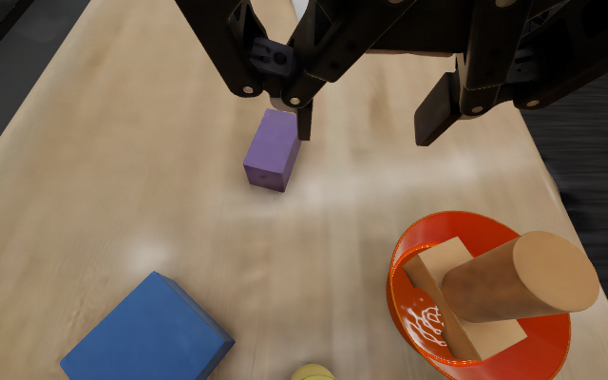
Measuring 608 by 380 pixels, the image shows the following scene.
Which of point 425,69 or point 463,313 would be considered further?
point 425,69

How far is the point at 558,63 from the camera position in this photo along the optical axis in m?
0.105

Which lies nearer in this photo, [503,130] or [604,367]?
[604,367]

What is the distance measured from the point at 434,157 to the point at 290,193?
16.3 centimetres

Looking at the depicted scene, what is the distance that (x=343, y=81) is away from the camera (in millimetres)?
360

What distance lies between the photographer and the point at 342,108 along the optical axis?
338 mm

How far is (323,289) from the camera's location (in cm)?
23.9

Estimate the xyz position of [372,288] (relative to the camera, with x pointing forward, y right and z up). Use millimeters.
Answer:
(240, 59, -84)

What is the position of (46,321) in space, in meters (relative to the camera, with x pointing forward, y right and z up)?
(0.224, -0.206, -0.105)

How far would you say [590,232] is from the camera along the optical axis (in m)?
1.328

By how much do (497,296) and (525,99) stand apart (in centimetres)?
10.1

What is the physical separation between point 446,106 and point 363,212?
0.520 ft

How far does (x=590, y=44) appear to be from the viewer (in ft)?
0.289

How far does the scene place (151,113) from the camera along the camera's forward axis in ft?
1.079

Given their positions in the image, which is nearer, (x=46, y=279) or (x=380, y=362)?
(x=380, y=362)

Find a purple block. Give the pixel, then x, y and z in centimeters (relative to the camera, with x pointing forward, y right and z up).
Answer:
(266,159), at (25.6, -3.4, 2.8)

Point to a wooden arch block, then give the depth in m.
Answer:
(471, 336), 0.187 m

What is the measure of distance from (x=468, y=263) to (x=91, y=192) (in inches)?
13.13

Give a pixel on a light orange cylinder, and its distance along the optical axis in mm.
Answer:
(531, 259), 135 mm

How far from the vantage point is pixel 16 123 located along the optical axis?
319mm
